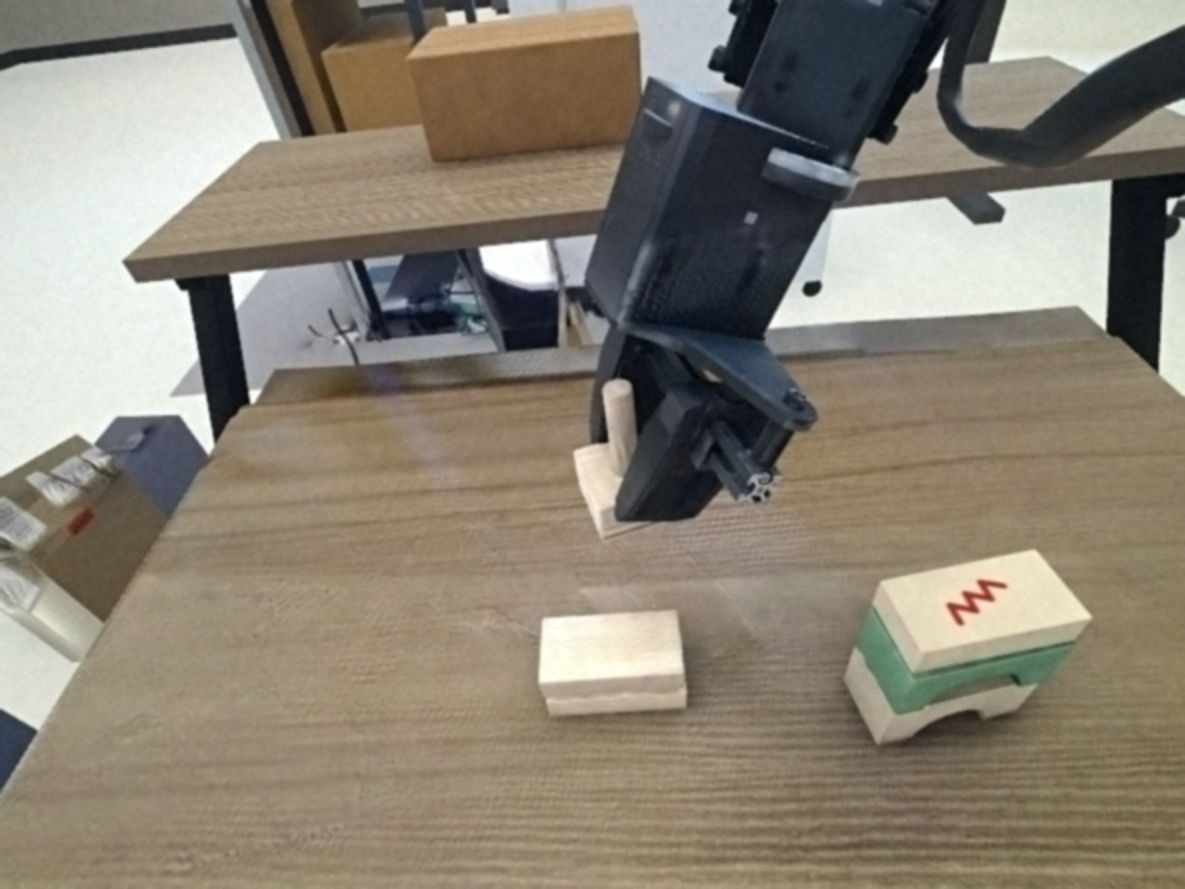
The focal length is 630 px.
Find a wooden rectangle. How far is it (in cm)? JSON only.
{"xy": [1040, 601], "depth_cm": 21.5}
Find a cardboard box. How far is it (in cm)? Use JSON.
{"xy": [588, 94], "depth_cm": 40.7}
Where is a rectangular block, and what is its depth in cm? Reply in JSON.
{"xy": [570, 656], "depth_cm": 26.6}
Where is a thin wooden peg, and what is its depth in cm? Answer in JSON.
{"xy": [617, 425], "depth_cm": 19.1}
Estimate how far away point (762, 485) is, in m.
0.154
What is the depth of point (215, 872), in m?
0.247
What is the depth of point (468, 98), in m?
0.408
